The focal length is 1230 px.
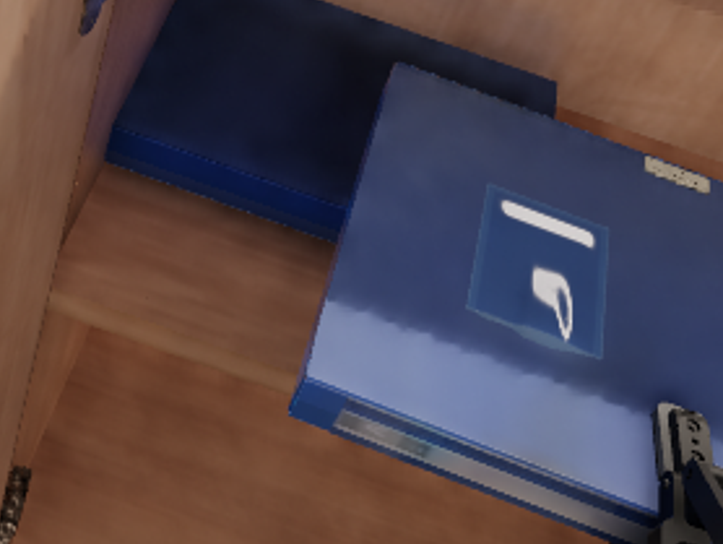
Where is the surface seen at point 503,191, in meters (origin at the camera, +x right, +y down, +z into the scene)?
(0.069, -0.041, 0.625)

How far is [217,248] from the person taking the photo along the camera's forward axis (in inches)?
33.55

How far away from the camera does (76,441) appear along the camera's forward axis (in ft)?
3.976

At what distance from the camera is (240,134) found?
87.8 cm

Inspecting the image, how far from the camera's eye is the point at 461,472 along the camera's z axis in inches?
20.83

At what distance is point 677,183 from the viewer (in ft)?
2.211

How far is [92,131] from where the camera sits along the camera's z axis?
775mm

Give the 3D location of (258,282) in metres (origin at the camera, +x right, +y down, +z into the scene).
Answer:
(-0.071, 0.007, 0.844)

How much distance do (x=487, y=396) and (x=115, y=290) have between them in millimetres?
342

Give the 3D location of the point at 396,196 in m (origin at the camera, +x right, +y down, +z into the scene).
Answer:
(0.016, -0.037, 0.598)

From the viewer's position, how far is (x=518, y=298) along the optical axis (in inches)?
22.76

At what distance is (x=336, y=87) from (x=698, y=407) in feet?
1.503

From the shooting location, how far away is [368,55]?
3.237 ft

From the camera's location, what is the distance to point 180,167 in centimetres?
86.0
